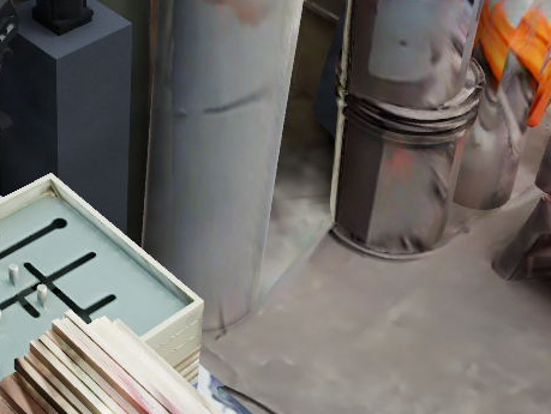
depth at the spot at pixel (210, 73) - 2.38 metres
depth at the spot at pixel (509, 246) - 2.93 metres
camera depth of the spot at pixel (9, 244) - 1.63 metres
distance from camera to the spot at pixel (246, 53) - 2.36 metres
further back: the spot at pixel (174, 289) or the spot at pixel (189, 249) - the spot at pixel (189, 249)
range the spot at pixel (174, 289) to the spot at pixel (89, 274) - 0.11 metres
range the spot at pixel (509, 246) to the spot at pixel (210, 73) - 0.88 metres
